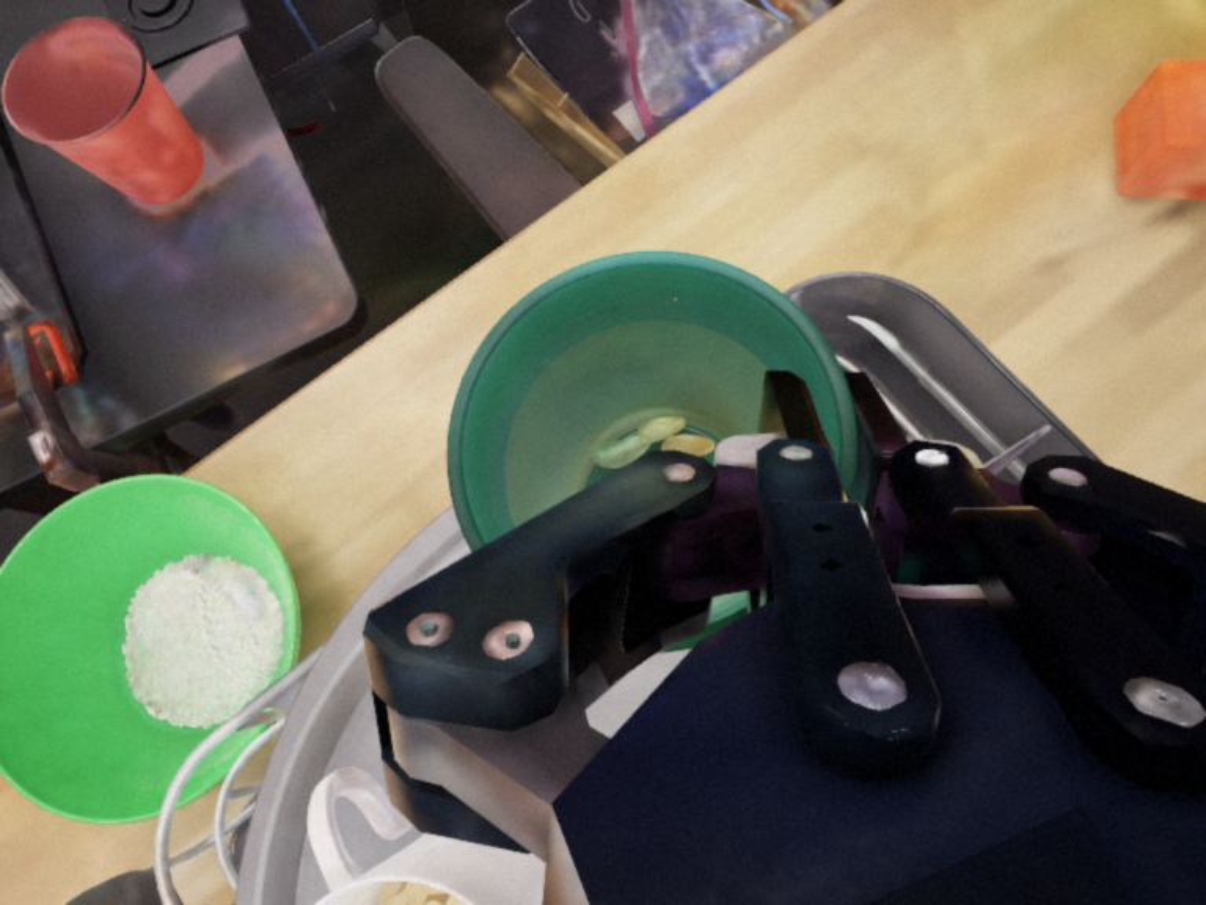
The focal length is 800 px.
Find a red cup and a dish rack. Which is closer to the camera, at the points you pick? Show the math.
Red cup: pixel (109, 91), depth ≈ 48.2 cm
Dish rack: pixel (164, 891), depth ≈ 29.8 cm
Depths: 29.8 < 48.2
Closer to the camera: dish rack
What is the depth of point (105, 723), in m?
0.413
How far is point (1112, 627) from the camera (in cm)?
8.1
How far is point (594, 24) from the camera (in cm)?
80.0
